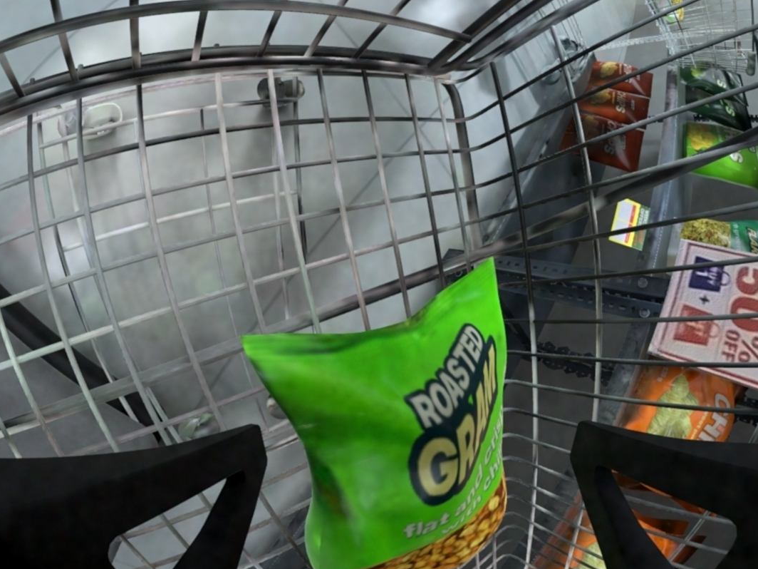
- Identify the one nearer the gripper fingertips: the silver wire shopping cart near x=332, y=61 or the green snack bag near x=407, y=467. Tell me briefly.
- The green snack bag is nearest.
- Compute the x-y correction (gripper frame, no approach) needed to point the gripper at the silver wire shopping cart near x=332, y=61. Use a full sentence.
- It's 39 mm to the left and 139 mm up in the gripper's frame.
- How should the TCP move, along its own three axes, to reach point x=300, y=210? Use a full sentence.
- Move the gripper 150 mm to the left, 76 mm up and 388 mm forward.
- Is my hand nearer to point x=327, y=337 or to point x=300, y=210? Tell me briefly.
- Go with point x=327, y=337.
